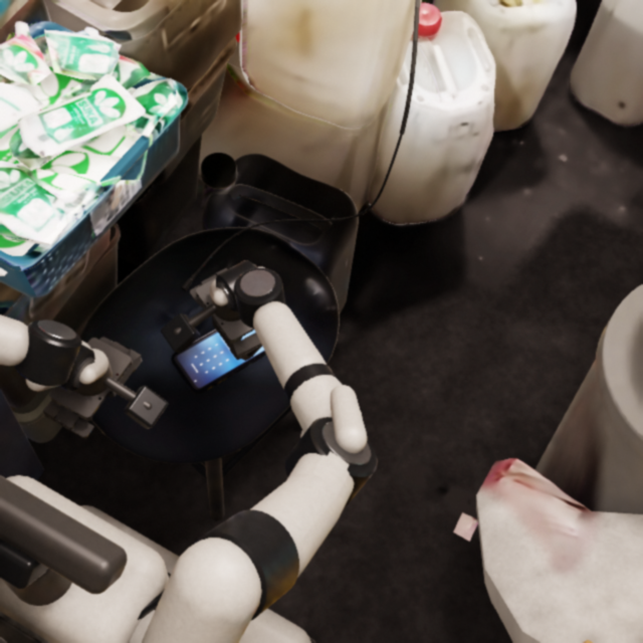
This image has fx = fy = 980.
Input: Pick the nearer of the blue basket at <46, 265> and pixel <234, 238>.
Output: blue basket at <46, 265>
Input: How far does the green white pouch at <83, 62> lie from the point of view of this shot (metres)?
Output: 1.29
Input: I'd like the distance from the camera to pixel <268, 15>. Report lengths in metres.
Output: 1.60
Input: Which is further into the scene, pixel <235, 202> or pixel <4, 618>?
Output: pixel <235, 202>
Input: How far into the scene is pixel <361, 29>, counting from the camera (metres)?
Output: 1.55
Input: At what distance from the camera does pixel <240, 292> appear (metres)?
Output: 1.27
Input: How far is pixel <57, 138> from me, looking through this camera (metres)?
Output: 1.20
